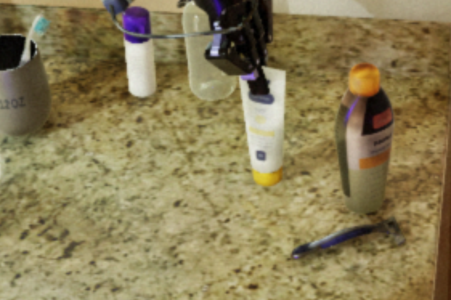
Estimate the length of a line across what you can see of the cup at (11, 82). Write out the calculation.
Real size ≈ 12.5 cm
Opposite edges: (0, 35), (24, 134)
Size in the image = √((24 − 0)² + (134 − 35)²) = 102 px
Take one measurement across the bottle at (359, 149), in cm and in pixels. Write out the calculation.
Real size ≈ 6.4 cm
Opposite edges: (335, 148), (391, 151)
Size in the image = √((391 − 335)² + (151 − 148)²) = 56 px
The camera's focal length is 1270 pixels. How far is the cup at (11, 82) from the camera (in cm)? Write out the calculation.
Distance from the camera = focal length × real size / size in the image = 1270 × 12.5 / 102 = 155.6 cm
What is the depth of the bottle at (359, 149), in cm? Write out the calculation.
Distance from the camera = focal length × real size / size in the image = 1270 × 6.4 / 56 = 145.1 cm
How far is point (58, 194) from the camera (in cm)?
148.9
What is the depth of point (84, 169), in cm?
152.3
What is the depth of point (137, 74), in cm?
160.4
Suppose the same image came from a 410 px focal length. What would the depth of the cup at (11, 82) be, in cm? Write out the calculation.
Distance from the camera = focal length × real size / size in the image = 410 × 12.5 / 102 = 50.2 cm
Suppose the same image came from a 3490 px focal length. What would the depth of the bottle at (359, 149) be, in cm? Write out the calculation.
Distance from the camera = focal length × real size / size in the image = 3490 × 6.4 / 56 = 398.9 cm
